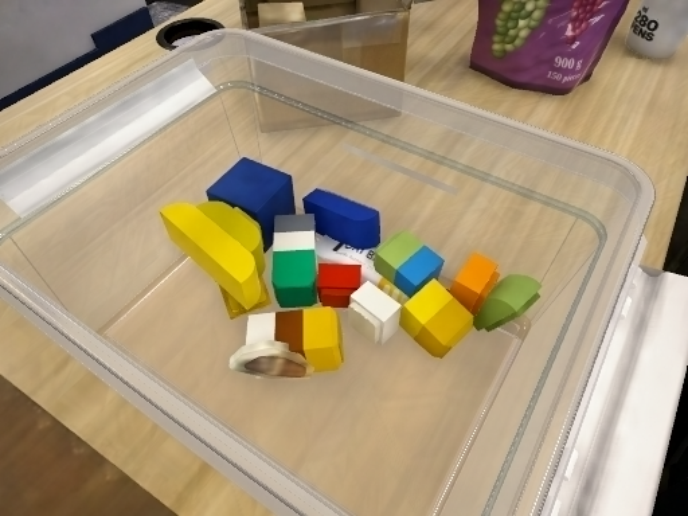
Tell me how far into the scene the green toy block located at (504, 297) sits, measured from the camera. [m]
I'd say 0.327 m.

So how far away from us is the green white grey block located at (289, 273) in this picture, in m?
Somewhere near 0.359 m.

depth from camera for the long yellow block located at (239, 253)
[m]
The camera is 0.330 m from the long yellow block located at (239, 253).

